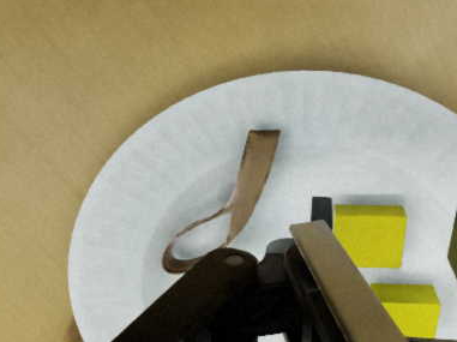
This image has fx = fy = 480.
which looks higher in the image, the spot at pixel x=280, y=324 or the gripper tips The gripper tips
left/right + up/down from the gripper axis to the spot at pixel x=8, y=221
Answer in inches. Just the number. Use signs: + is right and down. -7.0, +1.1
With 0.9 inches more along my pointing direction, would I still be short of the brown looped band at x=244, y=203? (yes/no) Yes
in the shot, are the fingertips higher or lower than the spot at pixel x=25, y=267 Higher
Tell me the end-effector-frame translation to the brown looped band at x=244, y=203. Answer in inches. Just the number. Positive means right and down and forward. -2.3, +0.4, +1.5
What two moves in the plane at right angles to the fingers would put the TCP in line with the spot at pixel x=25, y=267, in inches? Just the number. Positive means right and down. -6.9, +2.2
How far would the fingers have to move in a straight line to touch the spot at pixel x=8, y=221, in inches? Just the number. 7.4
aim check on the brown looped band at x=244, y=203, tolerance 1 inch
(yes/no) No
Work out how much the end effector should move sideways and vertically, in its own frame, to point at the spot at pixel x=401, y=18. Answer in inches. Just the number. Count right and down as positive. +0.2, -2.5
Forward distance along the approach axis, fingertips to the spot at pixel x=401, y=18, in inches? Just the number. 2.2
